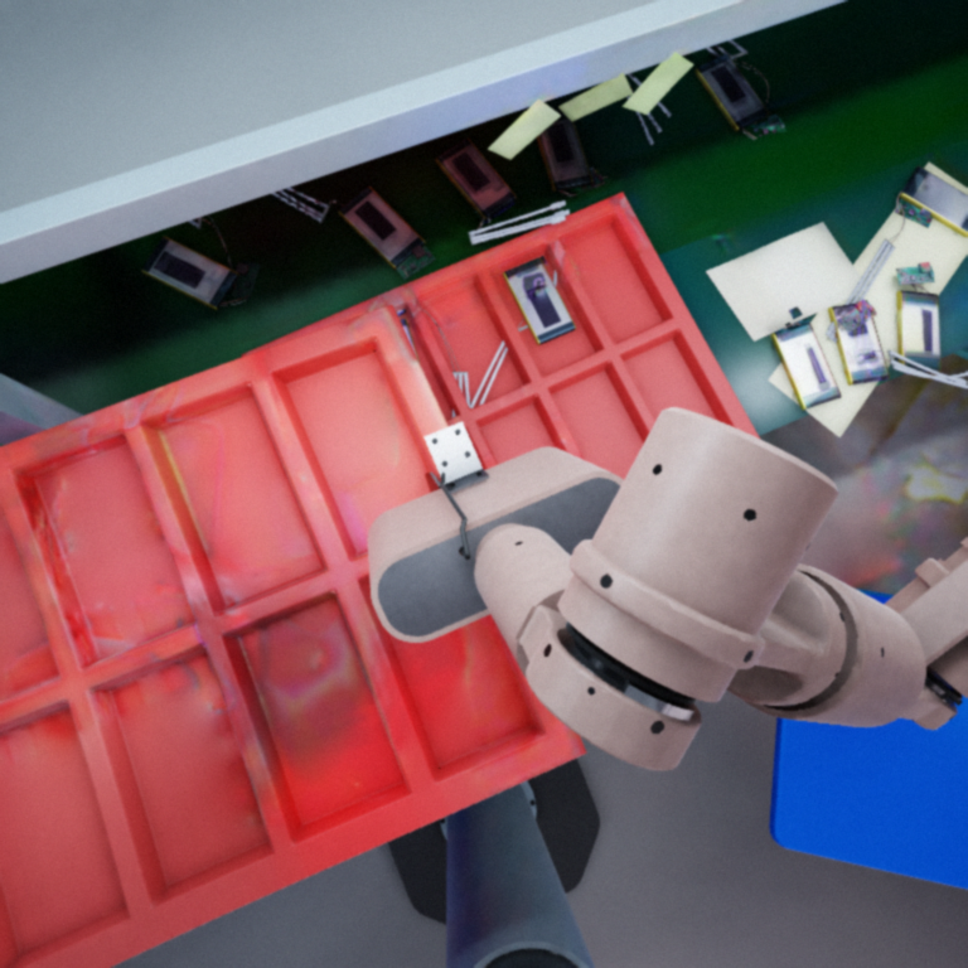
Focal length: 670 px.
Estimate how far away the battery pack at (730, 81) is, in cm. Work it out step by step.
Real size ≈ 13.9 cm
Edges: (716, 51), (756, 132)
Size in pixels = sqrt((756 - 716)^2 + (132 - 51)^2) = 90 px
Depth = focal length * real size / size in pixels = 670 * 13.9 / 90 = 103.5 cm
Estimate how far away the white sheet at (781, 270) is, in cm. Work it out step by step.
Real size ≈ 11.6 cm
Edges: (769, 244), (803, 318)
Size in pixels = sqrt((803 - 769)^2 + (318 - 244)^2) = 81 px
Depth = focal length * real size / size in pixels = 670 * 11.6 / 81 = 96.0 cm
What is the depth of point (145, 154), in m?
0.448
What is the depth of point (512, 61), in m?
0.473
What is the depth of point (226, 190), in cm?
46.5
